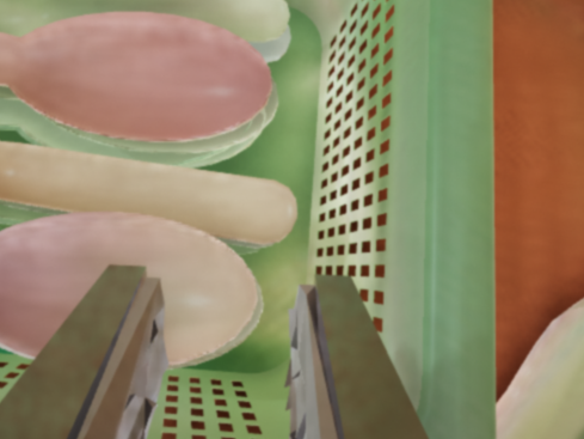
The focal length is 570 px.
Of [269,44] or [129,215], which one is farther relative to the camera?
[269,44]

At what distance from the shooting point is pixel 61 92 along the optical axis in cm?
12.8

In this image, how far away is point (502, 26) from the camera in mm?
163

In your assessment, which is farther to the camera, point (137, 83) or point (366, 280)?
point (137, 83)

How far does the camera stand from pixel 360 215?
0.116 metres

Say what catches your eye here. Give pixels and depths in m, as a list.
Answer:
- plastic spoon [173,67]: 0.129 m

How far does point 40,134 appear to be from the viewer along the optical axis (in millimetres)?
132

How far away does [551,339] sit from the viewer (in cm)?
12.9

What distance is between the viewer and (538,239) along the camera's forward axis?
150 mm

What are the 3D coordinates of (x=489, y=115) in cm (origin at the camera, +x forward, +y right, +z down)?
(9.5, 3.3, -1.7)

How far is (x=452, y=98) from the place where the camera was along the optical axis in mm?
95

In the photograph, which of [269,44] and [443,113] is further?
[269,44]

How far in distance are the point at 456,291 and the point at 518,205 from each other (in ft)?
0.242

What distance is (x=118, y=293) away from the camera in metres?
0.061

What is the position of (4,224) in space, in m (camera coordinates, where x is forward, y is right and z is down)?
(0.128, -0.065, 0.001)

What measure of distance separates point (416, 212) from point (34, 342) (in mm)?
75

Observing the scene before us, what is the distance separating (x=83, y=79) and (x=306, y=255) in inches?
2.63

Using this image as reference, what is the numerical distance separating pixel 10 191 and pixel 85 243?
18 millimetres
